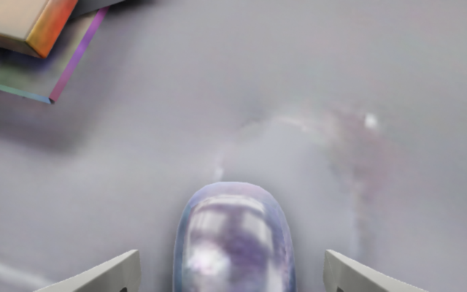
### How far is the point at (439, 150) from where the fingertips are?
12.3 centimetres.

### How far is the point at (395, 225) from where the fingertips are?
8.3 centimetres.

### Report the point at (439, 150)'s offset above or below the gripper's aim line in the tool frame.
3.7 centimetres up.

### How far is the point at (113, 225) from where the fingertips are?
6.2 centimetres.

